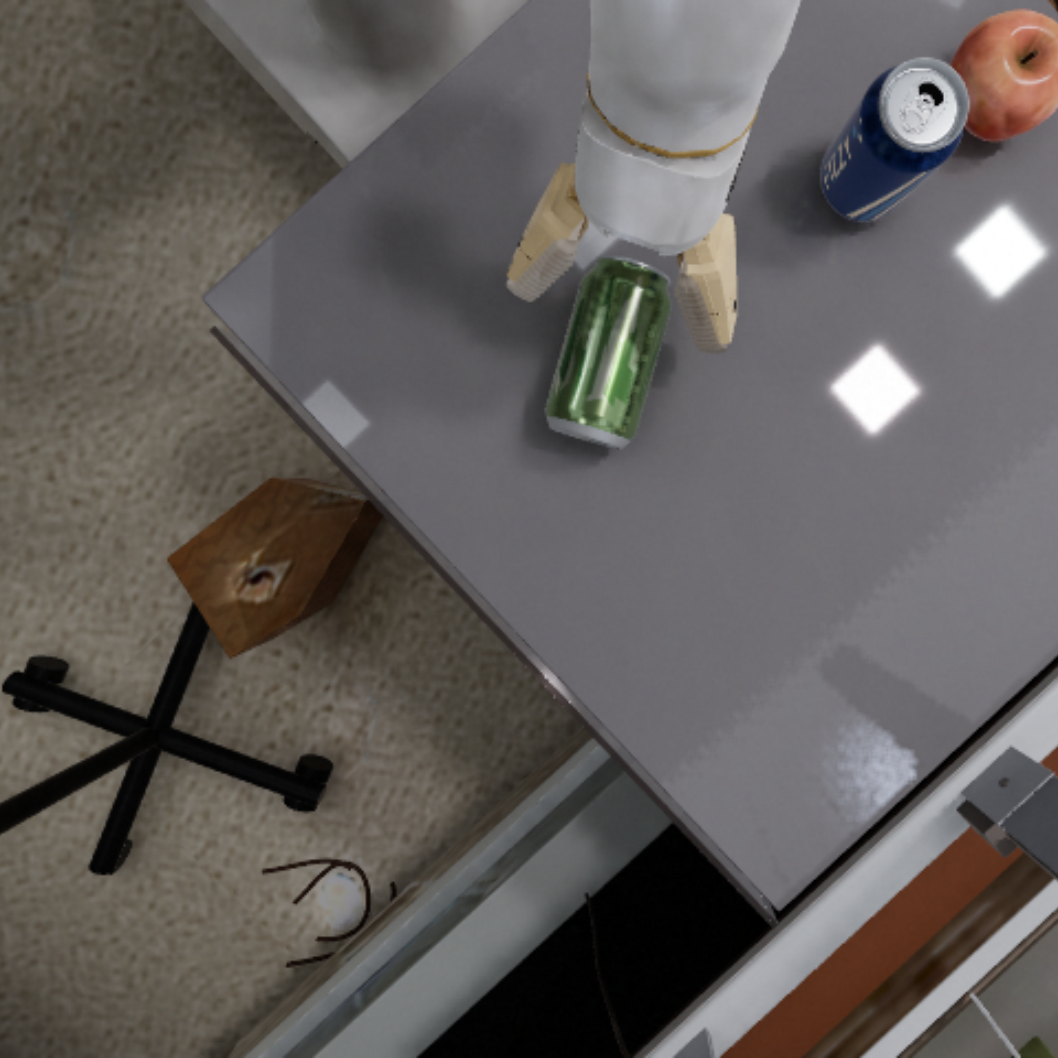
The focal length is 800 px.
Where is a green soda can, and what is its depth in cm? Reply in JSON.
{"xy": [602, 411], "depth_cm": 53.1}
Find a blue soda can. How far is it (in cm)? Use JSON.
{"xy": [907, 98], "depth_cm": 47.8}
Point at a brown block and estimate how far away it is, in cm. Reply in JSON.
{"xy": [256, 567], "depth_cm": 127.2}
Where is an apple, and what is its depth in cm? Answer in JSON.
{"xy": [1037, 67], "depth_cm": 53.6}
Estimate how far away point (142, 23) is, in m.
1.373
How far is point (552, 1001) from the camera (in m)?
0.838
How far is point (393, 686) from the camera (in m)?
1.452
